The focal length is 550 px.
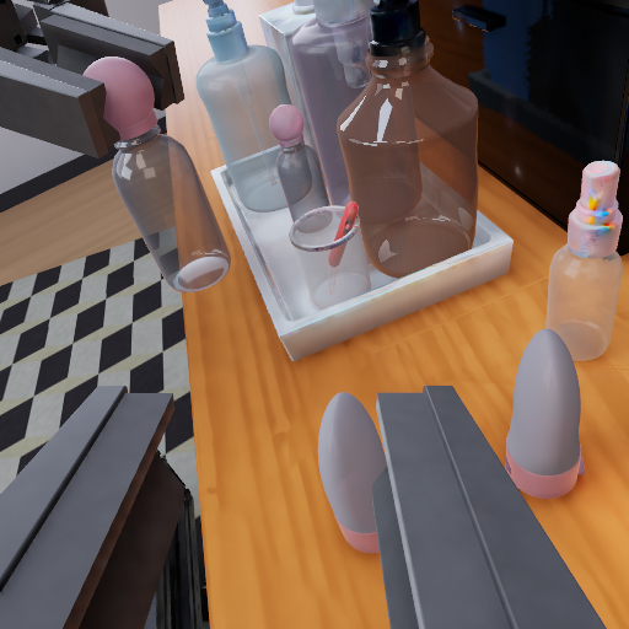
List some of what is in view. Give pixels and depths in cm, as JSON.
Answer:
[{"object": "brown pump bottle", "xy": [420, 133], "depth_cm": 28.5}, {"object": "clear bottle", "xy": [150, 187], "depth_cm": 20.6}, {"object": "small spray bottle", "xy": [585, 331], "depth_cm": 27.8}]

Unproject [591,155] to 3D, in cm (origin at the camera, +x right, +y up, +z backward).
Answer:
(16.3, 9.4, -32.1)

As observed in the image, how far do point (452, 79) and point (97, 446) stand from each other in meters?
0.46

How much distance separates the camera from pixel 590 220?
243 millimetres

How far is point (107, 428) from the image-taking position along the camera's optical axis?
3.04 inches

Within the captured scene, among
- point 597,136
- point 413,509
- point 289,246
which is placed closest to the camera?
point 413,509

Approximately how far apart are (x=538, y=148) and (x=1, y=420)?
1569mm

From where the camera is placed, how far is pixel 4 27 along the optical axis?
0.23 meters

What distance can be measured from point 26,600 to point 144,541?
2.7 centimetres

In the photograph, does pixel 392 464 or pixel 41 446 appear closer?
pixel 392 464

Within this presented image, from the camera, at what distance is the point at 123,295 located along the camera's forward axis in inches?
70.98

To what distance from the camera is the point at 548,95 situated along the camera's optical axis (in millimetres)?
338

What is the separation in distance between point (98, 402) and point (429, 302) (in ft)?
0.96

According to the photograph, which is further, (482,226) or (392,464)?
(482,226)

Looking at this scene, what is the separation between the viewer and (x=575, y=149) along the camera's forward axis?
1.093 ft

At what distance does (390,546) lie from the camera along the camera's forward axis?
0.258 feet

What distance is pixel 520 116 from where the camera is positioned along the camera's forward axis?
1.235 ft

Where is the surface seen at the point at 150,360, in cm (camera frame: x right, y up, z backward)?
(-46.1, -13.0, -153.4)
